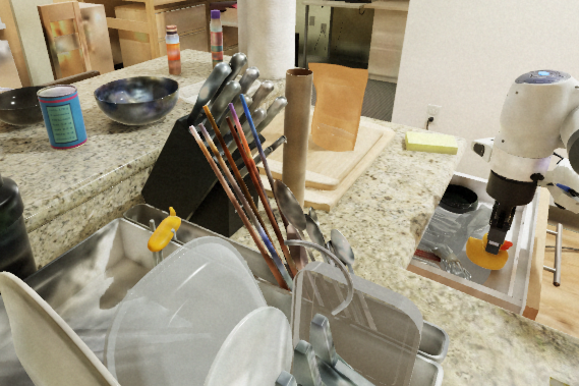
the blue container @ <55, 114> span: 0.13 m
